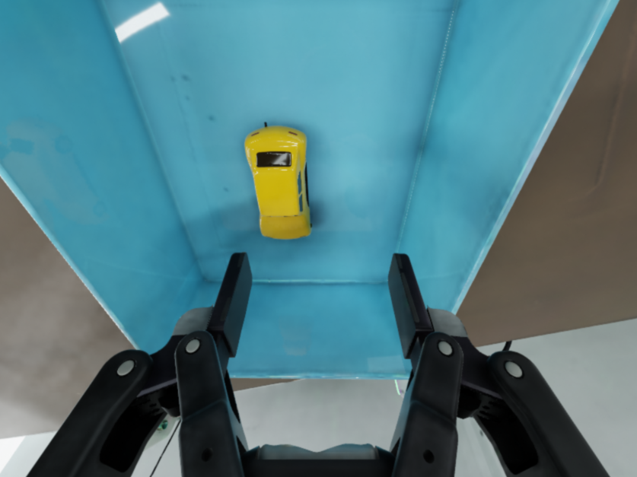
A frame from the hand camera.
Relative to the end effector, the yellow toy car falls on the left.
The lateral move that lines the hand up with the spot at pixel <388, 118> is 5.2 centimetres to the right.
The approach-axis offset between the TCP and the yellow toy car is 7.8 centimetres.
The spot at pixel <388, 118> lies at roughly 20.6 centimetres from the camera.
